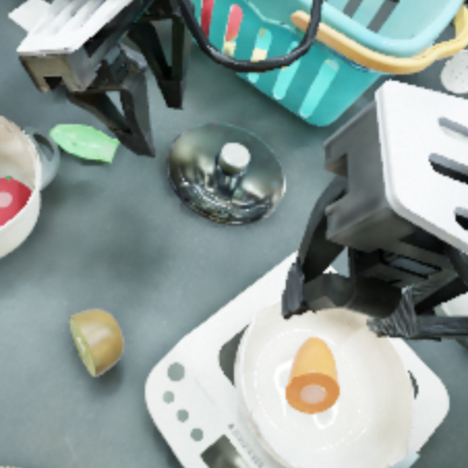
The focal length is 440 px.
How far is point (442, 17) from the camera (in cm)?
36.1
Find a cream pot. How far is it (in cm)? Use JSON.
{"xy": [7, 141], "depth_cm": 35.0}
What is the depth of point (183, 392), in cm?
29.1
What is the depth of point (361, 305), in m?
0.146
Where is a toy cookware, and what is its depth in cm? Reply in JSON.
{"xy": [226, 187], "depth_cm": 39.0}
